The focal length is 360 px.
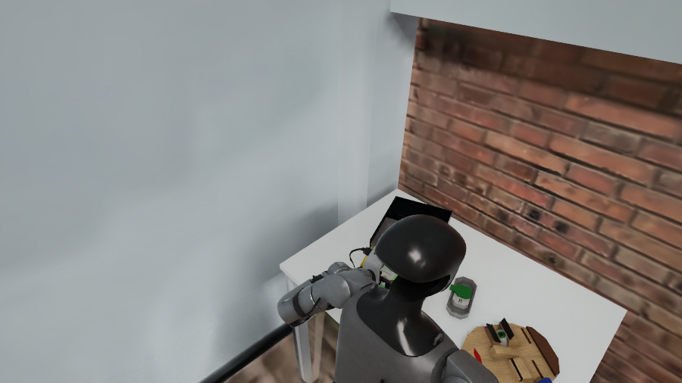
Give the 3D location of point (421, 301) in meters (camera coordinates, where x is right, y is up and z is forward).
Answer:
(0.132, -0.182, 0.603)

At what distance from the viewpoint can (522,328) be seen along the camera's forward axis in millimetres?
951

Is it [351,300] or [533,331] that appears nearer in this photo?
[351,300]

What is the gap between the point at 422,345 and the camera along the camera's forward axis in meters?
0.586

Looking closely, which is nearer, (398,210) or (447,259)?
(447,259)

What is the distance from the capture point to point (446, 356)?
23.73 inches

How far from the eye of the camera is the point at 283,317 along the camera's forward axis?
834 millimetres

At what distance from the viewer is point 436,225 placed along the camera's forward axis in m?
0.556

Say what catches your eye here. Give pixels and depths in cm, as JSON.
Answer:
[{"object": "dish", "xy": [466, 281], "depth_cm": 111.6}]

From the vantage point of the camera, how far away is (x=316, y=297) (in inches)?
30.10

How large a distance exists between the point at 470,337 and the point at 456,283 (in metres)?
0.207

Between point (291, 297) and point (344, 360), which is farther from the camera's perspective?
point (291, 297)

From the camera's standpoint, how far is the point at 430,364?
0.573 metres

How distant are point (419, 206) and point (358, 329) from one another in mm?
741

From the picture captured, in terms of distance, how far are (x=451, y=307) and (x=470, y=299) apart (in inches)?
2.67

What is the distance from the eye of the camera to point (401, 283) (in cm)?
62.9

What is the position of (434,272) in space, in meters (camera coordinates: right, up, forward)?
(0.134, -0.117, 0.528)

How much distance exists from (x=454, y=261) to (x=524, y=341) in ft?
1.764
